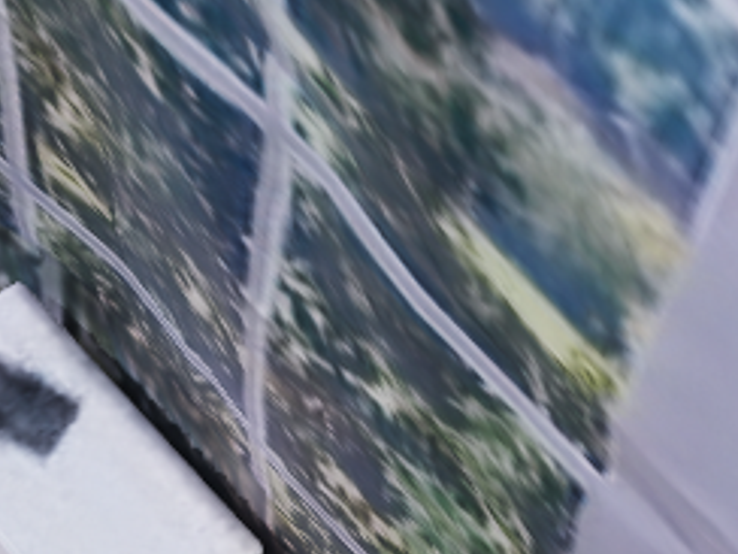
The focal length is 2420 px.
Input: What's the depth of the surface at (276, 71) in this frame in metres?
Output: Approximately 0.624 meters
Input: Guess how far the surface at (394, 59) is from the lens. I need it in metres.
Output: Approximately 0.544 meters
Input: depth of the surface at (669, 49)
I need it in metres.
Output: Approximately 0.456 meters
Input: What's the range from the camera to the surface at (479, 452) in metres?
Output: Approximately 0.657 meters
